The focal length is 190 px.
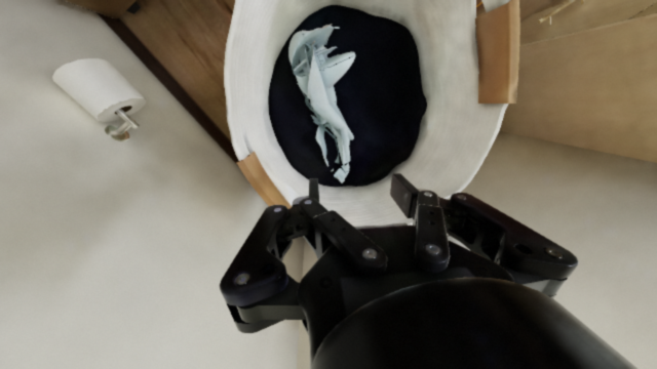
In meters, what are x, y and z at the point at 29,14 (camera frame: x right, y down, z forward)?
(-0.787, -0.447, 0.507)

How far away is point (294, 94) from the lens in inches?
15.74

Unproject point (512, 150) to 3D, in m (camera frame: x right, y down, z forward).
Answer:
(0.808, -0.151, 0.845)

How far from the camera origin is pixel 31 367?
0.27 metres

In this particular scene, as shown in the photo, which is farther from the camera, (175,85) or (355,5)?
(175,85)

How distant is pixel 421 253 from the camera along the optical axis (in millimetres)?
75

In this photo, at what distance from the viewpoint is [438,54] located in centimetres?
33.2

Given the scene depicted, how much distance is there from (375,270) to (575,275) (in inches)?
27.96

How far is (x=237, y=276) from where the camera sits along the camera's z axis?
0.07 meters

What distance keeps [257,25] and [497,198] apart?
2.928ft

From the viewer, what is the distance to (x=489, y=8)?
238 mm

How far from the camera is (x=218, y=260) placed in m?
0.60

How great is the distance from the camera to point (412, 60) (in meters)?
0.38

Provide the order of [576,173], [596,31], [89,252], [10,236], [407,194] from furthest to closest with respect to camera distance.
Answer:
[576,173]
[596,31]
[89,252]
[10,236]
[407,194]

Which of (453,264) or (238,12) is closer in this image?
(453,264)

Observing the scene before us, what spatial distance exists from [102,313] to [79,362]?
0.07m

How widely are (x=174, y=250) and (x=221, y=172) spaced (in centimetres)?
41.5
